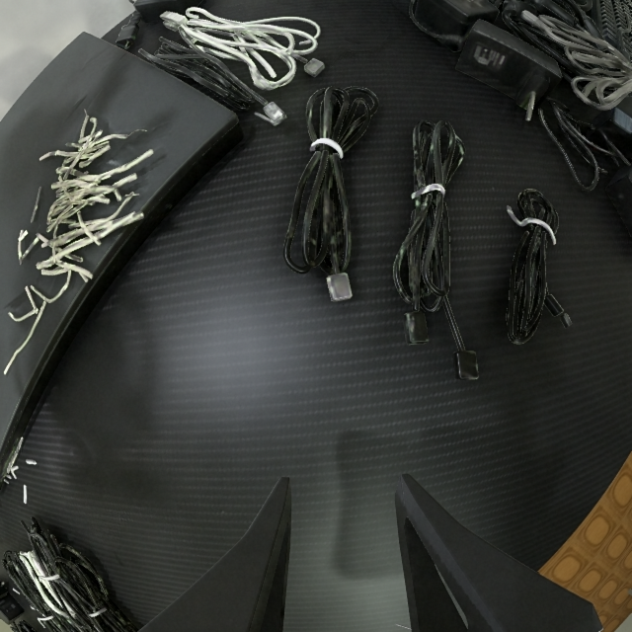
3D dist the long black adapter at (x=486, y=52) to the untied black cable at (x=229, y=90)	6.6 inches
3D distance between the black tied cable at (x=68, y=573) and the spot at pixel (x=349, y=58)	17.0 inches
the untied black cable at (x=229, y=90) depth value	6.2 inches
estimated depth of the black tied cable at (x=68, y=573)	5.5 inches
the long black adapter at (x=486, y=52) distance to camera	5.6 inches
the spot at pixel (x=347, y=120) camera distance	5.9 inches
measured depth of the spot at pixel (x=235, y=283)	6.4 inches
